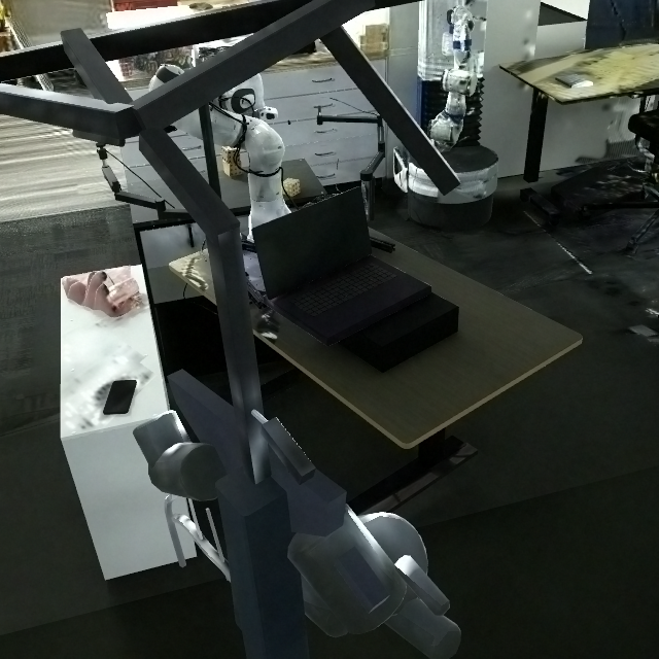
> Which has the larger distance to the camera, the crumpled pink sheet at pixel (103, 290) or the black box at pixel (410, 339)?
The crumpled pink sheet.
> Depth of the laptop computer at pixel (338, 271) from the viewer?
Roughly 2.3 m.
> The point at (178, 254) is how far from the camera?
Roughly 3.0 m.
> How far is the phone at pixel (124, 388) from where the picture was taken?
Roughly 2.2 m.
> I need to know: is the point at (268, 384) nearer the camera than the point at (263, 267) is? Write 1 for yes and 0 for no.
0
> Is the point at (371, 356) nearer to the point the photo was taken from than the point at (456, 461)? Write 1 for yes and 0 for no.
1
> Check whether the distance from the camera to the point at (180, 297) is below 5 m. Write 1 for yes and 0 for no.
1
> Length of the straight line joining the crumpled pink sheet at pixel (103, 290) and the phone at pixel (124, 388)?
Roughly 0.5 m.
